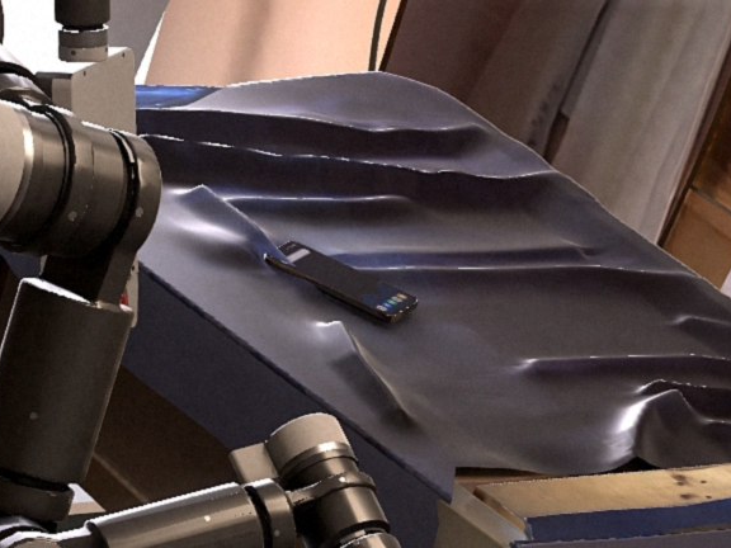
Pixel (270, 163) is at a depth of 13 ft.
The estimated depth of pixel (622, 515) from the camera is 11 ft.
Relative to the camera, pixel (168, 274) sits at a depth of 11 ft.
